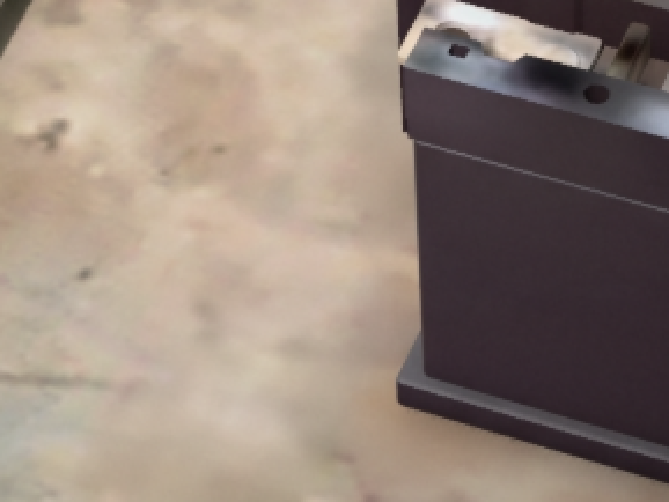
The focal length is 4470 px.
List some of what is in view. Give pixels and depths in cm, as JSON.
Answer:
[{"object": "dark terminal block", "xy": [635, 133], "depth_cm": 56.7}]

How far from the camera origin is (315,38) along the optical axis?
0.676m

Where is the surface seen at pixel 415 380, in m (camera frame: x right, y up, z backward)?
(0.011, -0.018, -0.623)

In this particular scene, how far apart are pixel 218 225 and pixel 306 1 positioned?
0.046 m

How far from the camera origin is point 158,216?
654mm

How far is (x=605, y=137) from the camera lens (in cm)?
57.0

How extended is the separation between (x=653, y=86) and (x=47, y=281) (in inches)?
4.23

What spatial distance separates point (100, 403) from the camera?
0.632 metres

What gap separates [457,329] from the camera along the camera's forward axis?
612mm

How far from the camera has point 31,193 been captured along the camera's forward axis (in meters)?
0.658

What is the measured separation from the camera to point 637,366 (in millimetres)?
603

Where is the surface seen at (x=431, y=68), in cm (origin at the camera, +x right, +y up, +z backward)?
(1.2, 2.4, -57.5)

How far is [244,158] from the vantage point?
66.0cm
